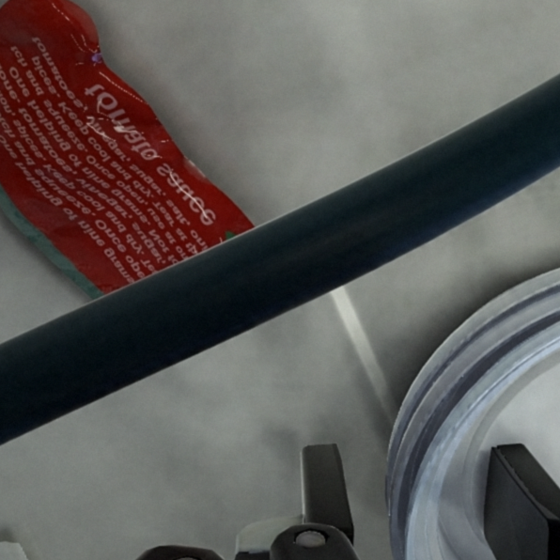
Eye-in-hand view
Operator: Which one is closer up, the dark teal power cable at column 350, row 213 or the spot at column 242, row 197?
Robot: dark teal power cable at column 350, row 213
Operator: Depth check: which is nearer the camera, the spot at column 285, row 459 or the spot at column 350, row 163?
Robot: spot at column 350, row 163
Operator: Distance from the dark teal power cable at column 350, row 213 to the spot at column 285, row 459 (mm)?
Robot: 121
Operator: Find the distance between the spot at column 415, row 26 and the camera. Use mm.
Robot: 148
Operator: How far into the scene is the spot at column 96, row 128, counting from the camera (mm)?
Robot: 143
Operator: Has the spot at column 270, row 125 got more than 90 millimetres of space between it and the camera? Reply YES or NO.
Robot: YES
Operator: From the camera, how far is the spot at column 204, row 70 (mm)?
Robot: 151
